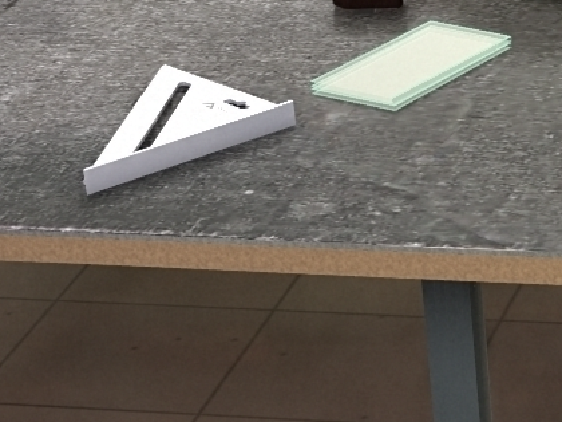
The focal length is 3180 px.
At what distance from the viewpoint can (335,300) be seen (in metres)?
4.085

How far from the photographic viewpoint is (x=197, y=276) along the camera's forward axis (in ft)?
13.777

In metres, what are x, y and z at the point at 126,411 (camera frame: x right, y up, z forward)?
(-0.186, -0.242, 3.843)

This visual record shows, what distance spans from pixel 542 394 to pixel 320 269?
151.9cm

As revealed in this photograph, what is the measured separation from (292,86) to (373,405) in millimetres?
1255

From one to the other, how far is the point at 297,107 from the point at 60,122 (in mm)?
191

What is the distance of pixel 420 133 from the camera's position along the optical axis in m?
2.464

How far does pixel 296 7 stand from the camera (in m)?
2.769

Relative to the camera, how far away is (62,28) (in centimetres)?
277.5

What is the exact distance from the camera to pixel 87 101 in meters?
2.601

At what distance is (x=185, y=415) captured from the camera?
3817mm

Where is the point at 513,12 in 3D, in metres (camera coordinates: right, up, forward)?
(0.197, 0.168, 2.703)

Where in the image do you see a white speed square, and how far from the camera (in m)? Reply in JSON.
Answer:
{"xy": [188, 125], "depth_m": 2.499}

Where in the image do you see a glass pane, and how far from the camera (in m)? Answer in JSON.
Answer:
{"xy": [460, 71], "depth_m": 2.574}

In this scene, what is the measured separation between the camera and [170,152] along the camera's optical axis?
2.443m
